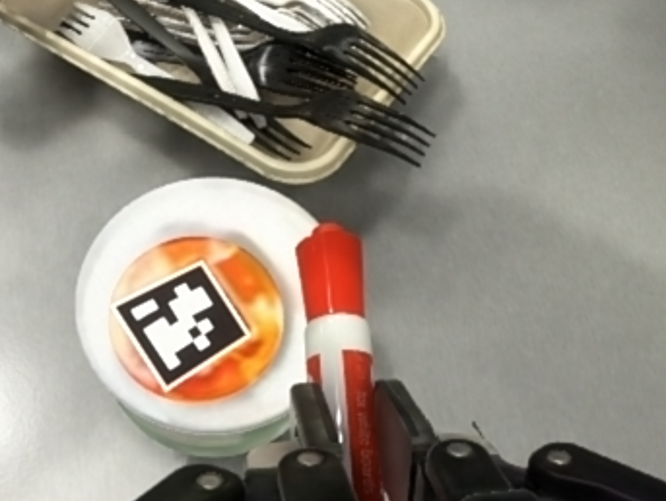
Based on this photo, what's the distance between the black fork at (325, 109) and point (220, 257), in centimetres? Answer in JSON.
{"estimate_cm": 10.3}

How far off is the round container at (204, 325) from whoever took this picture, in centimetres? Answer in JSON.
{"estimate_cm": 24.7}

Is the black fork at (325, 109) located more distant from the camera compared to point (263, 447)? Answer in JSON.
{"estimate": true}

